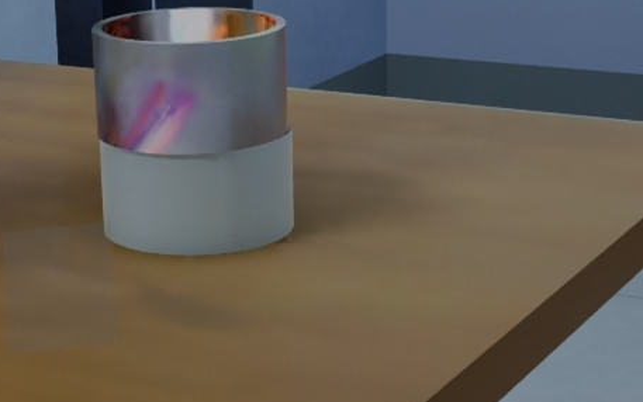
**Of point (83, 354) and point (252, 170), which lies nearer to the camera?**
Point (83, 354).

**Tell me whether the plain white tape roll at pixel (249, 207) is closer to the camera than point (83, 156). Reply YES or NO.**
YES.

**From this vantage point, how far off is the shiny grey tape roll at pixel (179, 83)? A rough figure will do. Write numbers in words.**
Twenty-nine inches.

